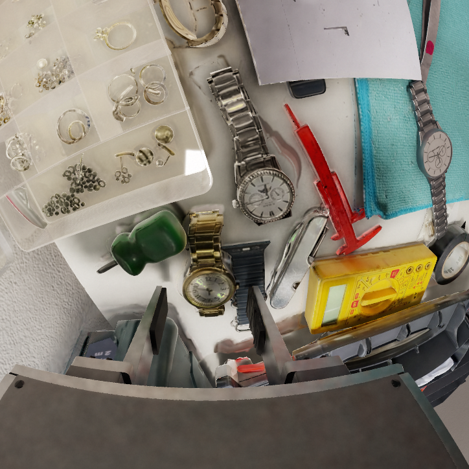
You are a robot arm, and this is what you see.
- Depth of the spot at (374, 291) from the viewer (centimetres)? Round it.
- About 19 cm
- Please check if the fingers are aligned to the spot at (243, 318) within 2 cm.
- No
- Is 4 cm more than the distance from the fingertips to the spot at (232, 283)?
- Yes
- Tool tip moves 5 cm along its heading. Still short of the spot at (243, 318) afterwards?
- No
